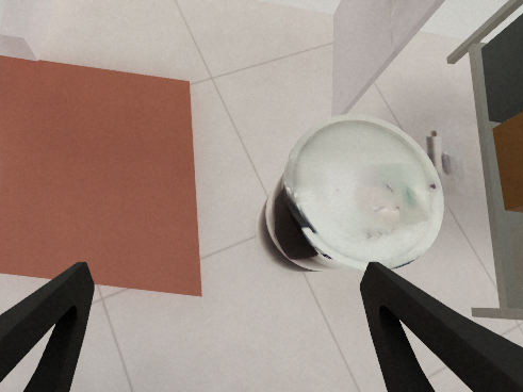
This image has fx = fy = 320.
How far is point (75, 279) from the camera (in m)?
0.103
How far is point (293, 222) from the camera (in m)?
0.628
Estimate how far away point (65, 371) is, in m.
0.098
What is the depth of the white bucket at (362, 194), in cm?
68.7
